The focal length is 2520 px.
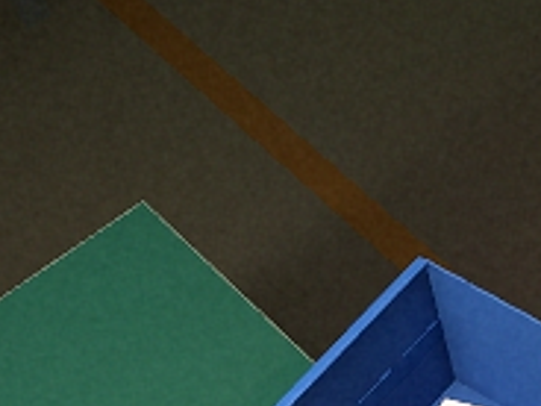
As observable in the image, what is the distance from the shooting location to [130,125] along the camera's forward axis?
3.961 m

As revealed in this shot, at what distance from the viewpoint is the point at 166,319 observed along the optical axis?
107.35 inches

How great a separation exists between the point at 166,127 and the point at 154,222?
1.132 meters

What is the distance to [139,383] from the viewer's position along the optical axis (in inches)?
105.32

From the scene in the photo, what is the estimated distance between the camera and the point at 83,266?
279.6cm

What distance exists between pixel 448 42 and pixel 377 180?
0.297 meters

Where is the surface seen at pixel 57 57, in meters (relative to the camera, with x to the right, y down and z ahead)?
(-0.345, -0.235, 4.088)

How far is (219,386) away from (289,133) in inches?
50.16

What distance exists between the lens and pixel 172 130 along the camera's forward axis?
12.920 ft

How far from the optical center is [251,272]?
3723 millimetres

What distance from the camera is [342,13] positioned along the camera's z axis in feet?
13.266

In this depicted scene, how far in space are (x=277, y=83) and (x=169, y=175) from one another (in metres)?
0.238

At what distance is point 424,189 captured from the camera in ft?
12.369

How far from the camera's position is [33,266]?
380.4 centimetres

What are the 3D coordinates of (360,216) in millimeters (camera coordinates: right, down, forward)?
(134, 20, 3756)

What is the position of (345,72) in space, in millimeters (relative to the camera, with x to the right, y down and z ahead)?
(118, -205, 3957)
